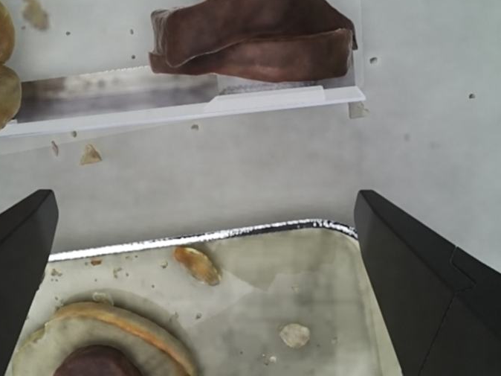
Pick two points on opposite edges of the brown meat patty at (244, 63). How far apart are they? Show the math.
True size ≈ 6.1 cm
Endpoints: (154, 73), (351, 52)
Size in the image = √((351 − 154)² + (73 − 52)²) = 198 px
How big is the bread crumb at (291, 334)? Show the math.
True size ≈ 1.2 cm
Endpoints: (281, 330), (307, 340)
Size in the image = √((307 − 281)² + (340 − 330)²) = 28 px
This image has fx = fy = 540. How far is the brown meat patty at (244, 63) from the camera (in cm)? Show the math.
Depth = focal length × true size / size in the image = 540 × 6.1 / 198 = 16.6 cm
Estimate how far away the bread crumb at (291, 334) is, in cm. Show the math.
Depth = focal length × true size / size in the image = 540 × 1.2 / 28 = 23.1 cm
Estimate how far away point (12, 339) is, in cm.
13.0
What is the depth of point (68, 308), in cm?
25.1
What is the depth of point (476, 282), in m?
0.105
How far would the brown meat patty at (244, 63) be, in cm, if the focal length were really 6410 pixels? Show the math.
Depth = focal length × true size / size in the image = 6410 × 6.1 / 198 = 197.5 cm
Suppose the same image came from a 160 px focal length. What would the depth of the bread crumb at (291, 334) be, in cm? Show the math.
Depth = focal length × true size / size in the image = 160 × 1.2 / 28 = 6.9 cm
